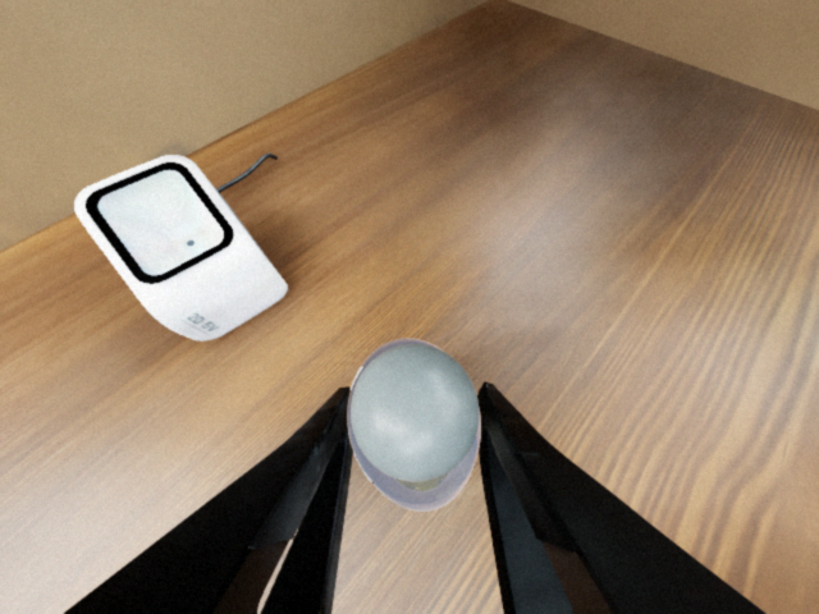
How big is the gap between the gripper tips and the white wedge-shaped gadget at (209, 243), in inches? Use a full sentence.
The Euclidean distance from the gripper fingertips to the white wedge-shaped gadget at (209, 243) is 9.7 inches.
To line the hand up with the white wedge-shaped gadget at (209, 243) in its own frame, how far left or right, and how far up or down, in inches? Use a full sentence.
Aligning the claw with the white wedge-shaped gadget at (209, 243) in the gripper's frame takes 7.2 inches to the left and 0.8 inches up.
